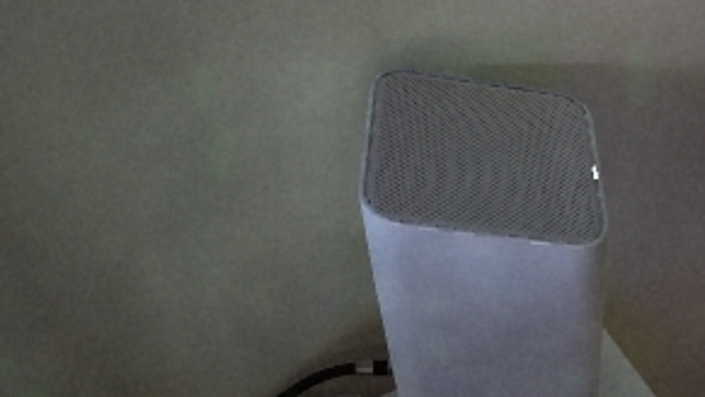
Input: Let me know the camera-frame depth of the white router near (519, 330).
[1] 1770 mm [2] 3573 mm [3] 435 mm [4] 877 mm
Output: [3] 435 mm
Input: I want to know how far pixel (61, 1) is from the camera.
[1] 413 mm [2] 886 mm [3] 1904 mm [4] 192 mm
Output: [1] 413 mm
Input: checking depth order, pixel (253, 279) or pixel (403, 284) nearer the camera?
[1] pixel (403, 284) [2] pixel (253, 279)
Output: [1] pixel (403, 284)
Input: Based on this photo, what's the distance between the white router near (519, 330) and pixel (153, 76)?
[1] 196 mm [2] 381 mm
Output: [1] 196 mm
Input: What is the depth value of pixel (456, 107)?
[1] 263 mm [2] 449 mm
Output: [2] 449 mm
